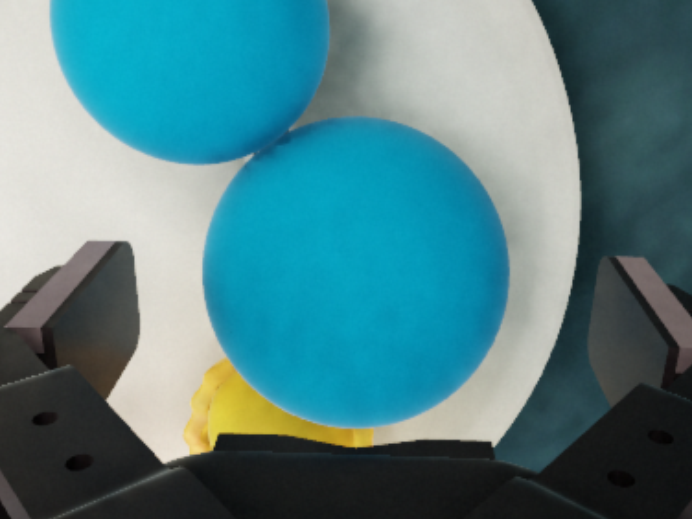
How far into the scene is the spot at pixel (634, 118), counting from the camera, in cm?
18 cm.
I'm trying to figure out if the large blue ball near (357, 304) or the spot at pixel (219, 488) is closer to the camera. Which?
Going with the spot at pixel (219, 488).
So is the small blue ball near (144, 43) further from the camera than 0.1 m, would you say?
Yes.
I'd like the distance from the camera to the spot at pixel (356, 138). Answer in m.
The camera is 0.14 m from the spot at pixel (356, 138).
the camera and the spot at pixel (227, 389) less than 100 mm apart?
No.
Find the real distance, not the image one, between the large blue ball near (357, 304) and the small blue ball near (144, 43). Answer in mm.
Around 54 mm, point to point.
